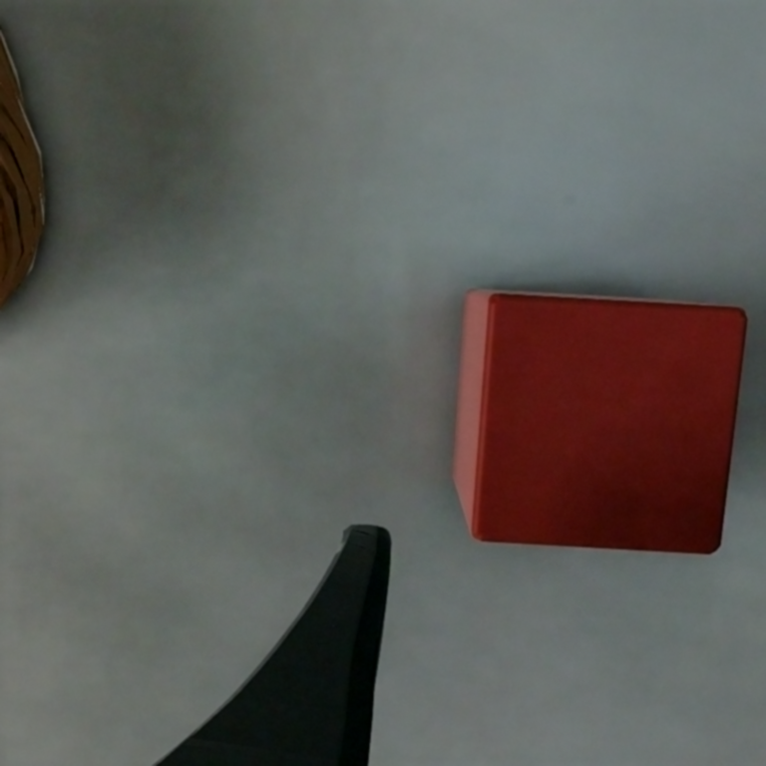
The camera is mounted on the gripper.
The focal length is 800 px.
Q: Does the red cube at (628, 389) stretch wider than 84 millimetres? Write 1 for yes and 0 for no.
A: 0
Q: Let me know the depth of the red cube at (628, 389).
A: Around 152 millimetres.
